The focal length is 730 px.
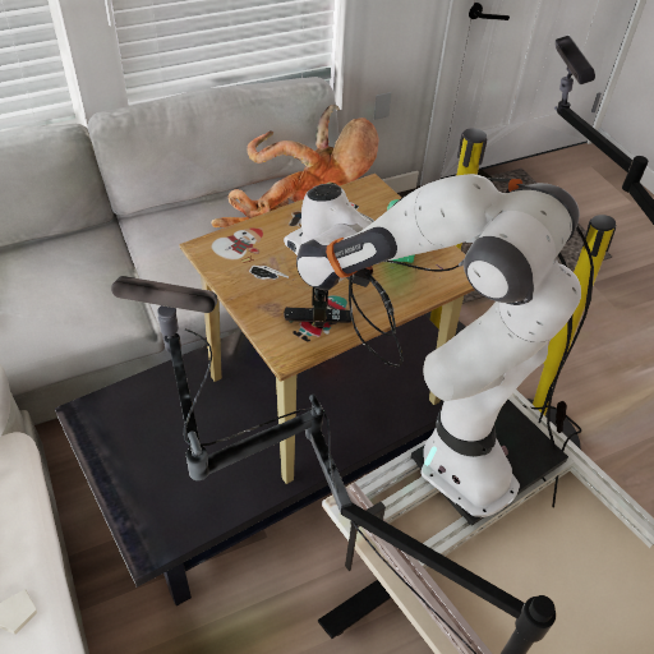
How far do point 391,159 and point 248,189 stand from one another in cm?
83.8

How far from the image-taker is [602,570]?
4.976ft

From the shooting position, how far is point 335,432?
6.835ft

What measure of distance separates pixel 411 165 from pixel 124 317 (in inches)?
66.21

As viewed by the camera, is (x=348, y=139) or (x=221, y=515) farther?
(x=348, y=139)

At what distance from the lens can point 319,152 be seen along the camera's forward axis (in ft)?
8.71

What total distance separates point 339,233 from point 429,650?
134.9cm

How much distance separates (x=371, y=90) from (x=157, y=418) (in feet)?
5.61

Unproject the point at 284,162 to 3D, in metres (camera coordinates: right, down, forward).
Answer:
(-0.165, -0.632, 2.813)

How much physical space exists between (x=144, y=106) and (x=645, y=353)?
2114 mm

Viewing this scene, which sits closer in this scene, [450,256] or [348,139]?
[450,256]

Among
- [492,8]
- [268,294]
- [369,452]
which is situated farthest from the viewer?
[492,8]

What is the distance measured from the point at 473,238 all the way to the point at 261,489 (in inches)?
41.58

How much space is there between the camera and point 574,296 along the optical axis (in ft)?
3.68

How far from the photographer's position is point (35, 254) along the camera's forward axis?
253.9 cm

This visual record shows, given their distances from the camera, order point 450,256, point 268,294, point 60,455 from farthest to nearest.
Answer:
point 60,455 → point 450,256 → point 268,294

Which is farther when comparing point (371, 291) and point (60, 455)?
point (60, 455)

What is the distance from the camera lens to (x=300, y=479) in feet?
6.48

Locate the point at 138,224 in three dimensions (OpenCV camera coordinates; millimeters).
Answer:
(-692, -378, 2683)

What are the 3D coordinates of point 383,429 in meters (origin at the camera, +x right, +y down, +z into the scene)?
(0.163, 0.295, 2.096)

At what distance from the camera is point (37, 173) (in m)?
2.44

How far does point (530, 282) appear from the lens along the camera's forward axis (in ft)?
3.50

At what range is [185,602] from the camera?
2.16 metres
